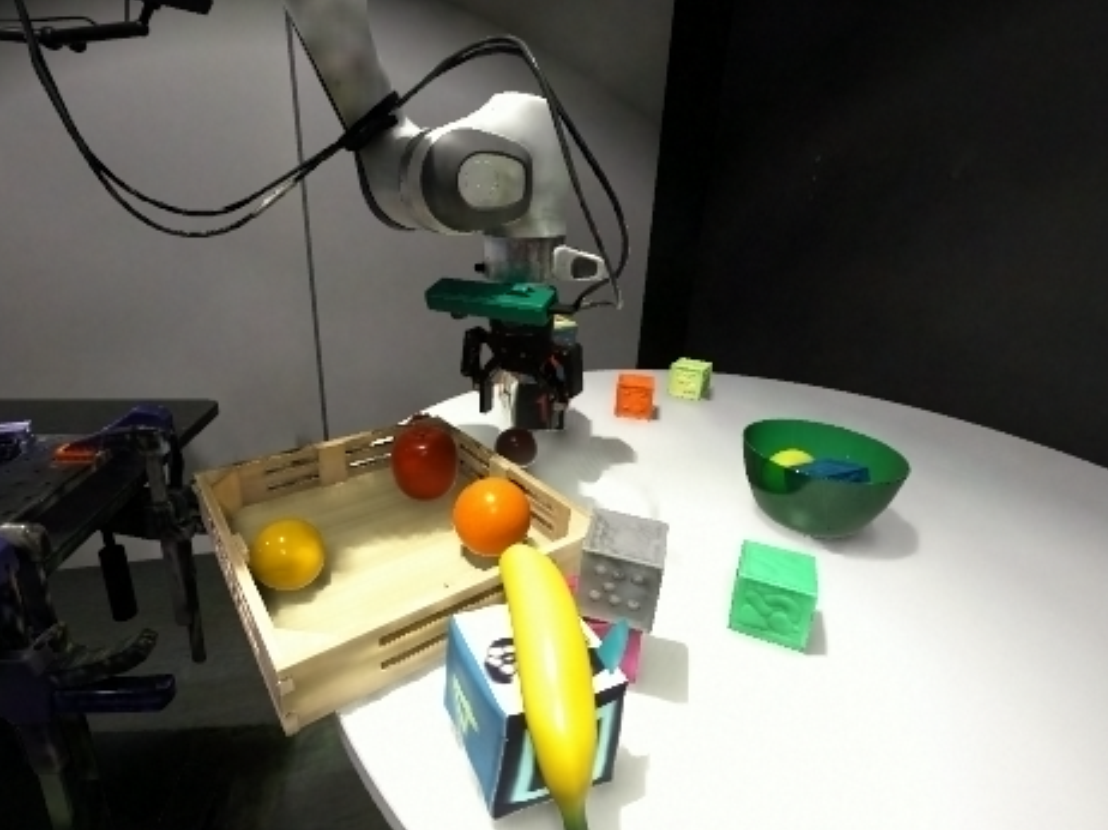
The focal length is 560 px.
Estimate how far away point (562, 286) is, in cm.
167.3
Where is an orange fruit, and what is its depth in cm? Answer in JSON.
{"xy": [480, 531], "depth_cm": 49.3}
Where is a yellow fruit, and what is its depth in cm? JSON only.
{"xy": [293, 548], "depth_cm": 46.0}
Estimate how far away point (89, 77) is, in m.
1.261
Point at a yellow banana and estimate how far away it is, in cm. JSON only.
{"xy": [550, 728], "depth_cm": 25.9}
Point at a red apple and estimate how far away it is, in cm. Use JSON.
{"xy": [416, 468], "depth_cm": 58.2}
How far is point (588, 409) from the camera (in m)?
0.901
